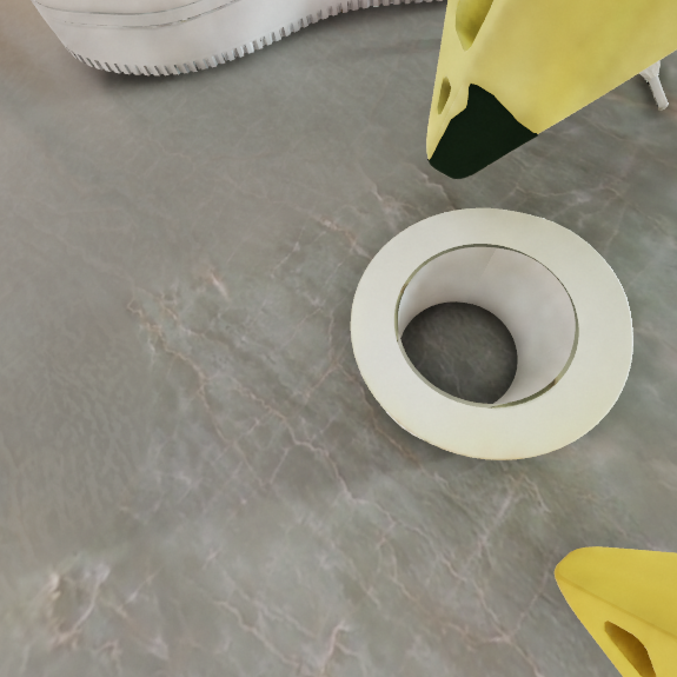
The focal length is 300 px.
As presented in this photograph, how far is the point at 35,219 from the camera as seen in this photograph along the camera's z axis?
170 mm

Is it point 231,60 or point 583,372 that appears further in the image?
point 231,60

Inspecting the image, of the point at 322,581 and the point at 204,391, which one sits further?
the point at 204,391

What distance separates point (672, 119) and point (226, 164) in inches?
7.53

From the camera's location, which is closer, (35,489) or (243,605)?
(243,605)

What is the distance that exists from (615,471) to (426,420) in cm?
7.1

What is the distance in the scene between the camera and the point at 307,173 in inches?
5.71

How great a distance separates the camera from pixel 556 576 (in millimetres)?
49

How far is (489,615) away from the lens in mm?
82

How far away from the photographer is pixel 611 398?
62 millimetres

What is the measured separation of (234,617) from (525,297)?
0.136 meters

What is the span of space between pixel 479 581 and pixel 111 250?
0.658ft

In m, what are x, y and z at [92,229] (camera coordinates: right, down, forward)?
(-0.119, -0.052, 0.160)

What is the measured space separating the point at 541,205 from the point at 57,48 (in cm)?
30.1

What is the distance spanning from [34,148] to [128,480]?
0.642 feet

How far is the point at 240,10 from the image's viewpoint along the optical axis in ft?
0.525

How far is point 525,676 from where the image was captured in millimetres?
76

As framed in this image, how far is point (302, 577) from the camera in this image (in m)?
0.094

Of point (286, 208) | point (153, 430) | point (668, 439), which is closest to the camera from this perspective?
point (668, 439)

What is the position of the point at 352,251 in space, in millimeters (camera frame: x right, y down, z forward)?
(7, -35, 128)

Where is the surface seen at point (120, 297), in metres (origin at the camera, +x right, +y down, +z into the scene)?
(-0.096, -0.017, 0.144)

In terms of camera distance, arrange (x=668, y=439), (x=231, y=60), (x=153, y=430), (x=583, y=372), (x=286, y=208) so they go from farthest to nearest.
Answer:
(x=231, y=60) → (x=286, y=208) → (x=153, y=430) → (x=668, y=439) → (x=583, y=372)

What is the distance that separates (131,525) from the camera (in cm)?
11.1
